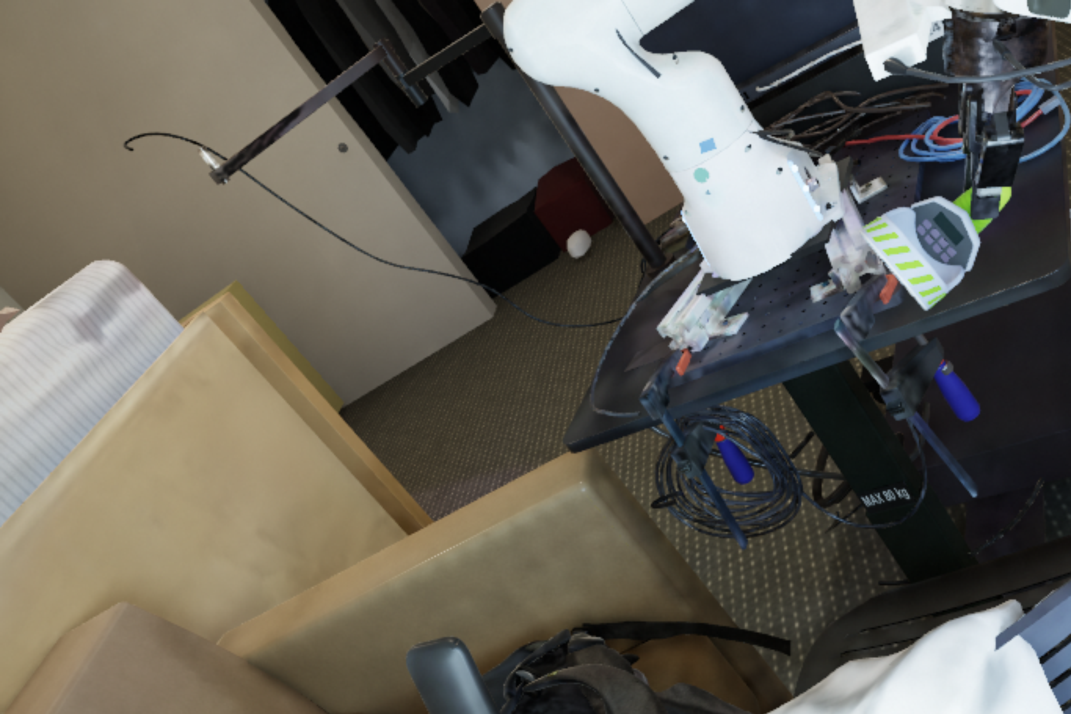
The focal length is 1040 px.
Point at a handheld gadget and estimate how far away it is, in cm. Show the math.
Location: (936, 253)
Edges: (911, 205), (966, 271)
Size in the image = sqrt((966 - 911)^2 + (271 - 205)^2) = 86 px
Physical size ≈ 7.3 cm
Distance = focal length * physical size / size in the image = 1040 * 7.3 / 86 = 88.3 cm
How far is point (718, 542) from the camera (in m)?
2.139
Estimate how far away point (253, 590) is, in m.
1.772
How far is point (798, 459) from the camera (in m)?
2.204
